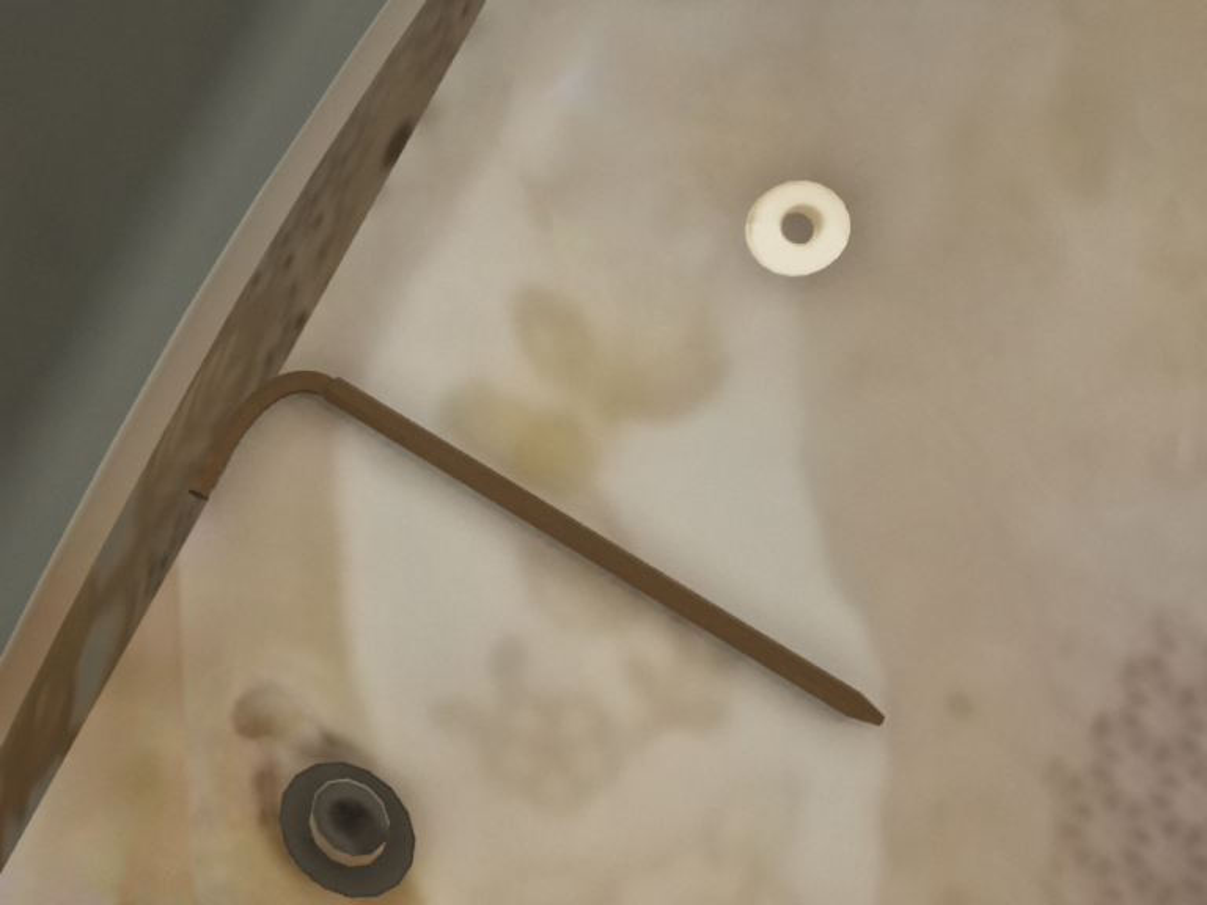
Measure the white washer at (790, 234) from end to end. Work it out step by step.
True span ~ 1.3 cm
Edge pixels: (762, 263), (834, 191)
Span in the image = sqrt((834 - 762)**2 + (263 - 191)**2) = 102 px
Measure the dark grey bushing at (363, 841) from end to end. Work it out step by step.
True span ~ 1.7 cm
Edge pixels: (287, 785), (405, 873)
Span in the image = sqrt((405 - 287)**2 + (873 - 785)**2) = 147 px
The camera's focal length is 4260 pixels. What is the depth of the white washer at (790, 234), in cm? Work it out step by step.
Depth = focal length * true span / span in the image = 4260 * 1.3 / 102 = 54.3 cm
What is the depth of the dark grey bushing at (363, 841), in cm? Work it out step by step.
Depth = focal length * true span / span in the image = 4260 * 1.7 / 147 = 49.3 cm
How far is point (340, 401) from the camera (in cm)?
51.4
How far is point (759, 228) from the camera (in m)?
0.523
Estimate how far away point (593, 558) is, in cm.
51.0
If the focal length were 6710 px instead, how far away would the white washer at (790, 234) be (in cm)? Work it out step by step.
Depth = focal length * true span / span in the image = 6710 * 1.3 / 102 = 85.5 cm
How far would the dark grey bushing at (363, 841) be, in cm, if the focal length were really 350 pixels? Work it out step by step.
Depth = focal length * true span / span in the image = 350 * 1.7 / 147 = 4.0 cm
